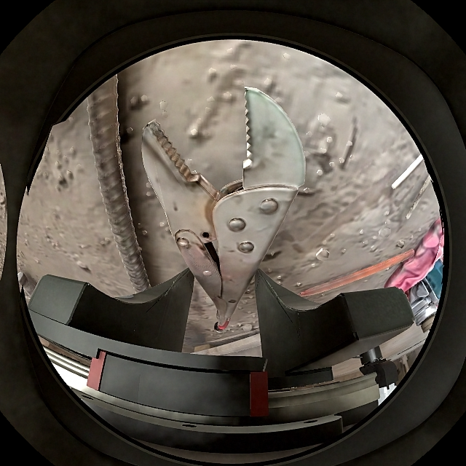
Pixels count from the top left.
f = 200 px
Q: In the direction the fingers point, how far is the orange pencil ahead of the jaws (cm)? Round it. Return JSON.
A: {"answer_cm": 2}
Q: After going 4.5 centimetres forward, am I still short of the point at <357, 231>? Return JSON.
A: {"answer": false}
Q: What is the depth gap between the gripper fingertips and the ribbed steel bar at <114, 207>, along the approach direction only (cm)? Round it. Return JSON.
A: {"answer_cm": 1}
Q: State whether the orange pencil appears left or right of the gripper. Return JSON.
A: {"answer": "right"}
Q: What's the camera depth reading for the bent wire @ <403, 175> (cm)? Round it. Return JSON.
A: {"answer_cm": 11}
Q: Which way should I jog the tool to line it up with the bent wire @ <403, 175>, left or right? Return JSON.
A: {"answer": "right"}
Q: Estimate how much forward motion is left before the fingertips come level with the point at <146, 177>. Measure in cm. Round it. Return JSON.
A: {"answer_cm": 3}
